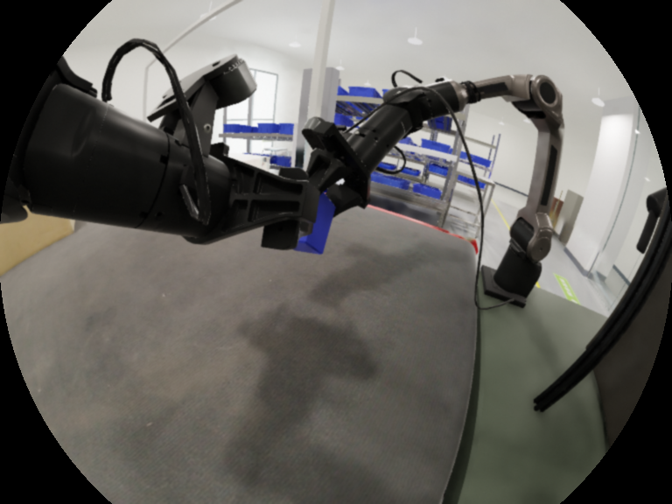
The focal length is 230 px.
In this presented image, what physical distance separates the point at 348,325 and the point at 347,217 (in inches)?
15.42

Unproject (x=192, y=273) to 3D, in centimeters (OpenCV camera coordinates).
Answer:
(-25.9, 3.9, 36.2)

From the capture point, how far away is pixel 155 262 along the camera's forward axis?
0.37m

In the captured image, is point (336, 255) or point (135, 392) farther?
point (336, 255)

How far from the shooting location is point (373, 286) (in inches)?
15.56

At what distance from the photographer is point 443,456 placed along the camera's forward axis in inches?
6.17

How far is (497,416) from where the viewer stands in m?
0.19

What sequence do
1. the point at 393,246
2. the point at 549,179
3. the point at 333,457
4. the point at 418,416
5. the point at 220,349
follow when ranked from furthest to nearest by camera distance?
the point at 393,246, the point at 549,179, the point at 220,349, the point at 418,416, the point at 333,457

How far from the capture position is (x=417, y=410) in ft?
0.68

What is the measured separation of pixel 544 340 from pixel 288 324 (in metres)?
0.47

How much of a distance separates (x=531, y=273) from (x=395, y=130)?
39.5 cm

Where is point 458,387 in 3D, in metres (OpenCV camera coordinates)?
(0.155, 0.172, 0.232)

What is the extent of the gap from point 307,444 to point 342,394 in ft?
0.23

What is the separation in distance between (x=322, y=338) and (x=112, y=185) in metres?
0.28

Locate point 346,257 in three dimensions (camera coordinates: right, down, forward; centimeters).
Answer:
(2.0, 1.1, 46.6)

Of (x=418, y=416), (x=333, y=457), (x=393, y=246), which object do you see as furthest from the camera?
(x=393, y=246)

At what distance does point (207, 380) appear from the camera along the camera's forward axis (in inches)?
8.19

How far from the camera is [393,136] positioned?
28.9 cm

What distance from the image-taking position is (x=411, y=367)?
258 millimetres

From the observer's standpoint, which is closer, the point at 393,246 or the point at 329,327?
the point at 329,327

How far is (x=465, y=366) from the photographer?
26.2 cm

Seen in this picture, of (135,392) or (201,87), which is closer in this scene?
(201,87)

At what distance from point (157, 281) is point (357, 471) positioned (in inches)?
16.17
